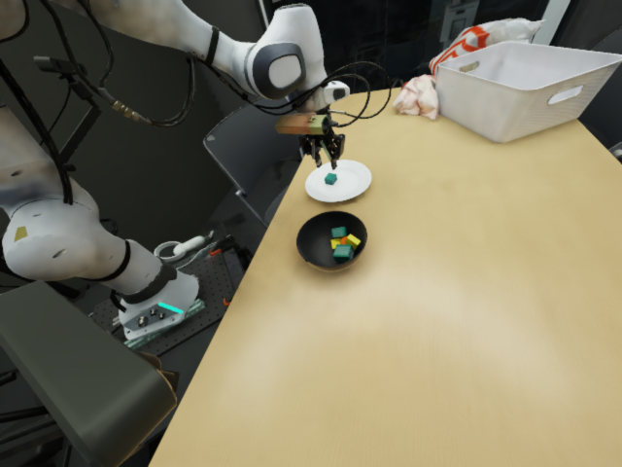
Depth estimate for the controller near (196,240), please. Use millimetres. Digits only.
823
The pale pink crumpled cloth near (421,90) and the green block near (339,254): which of them is farther from the lens?
pale pink crumpled cloth
distance from camera to the white plate near (347,179), in millimetres? Digits only.
744
For this image, determine the depth of the white plastic bin near (527,72). Use millimetres. Digits only.
787
Ranking the black bowl near (313,246) and the point at (132,209) by distance from the camera, which comes out farther?
point at (132,209)
Estimate the camera's range to the point at (484,199). Use millimetres. Digits only.
566
the depth at the point at (352,203), in millimetres? Digits only.
665
